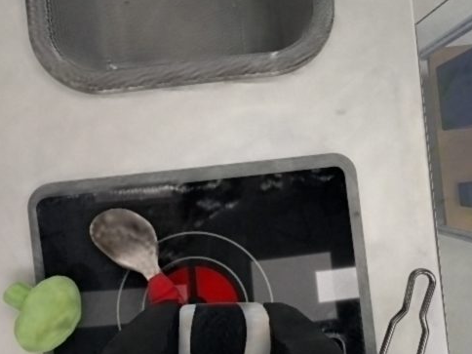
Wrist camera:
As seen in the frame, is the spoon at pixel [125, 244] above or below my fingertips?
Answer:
above
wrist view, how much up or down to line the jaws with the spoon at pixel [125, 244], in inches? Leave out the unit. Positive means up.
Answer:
+0.9
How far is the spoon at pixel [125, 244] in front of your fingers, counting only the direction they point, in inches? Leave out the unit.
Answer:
2.2
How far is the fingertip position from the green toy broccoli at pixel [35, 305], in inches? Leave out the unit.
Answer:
3.8
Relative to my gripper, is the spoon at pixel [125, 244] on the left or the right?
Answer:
left
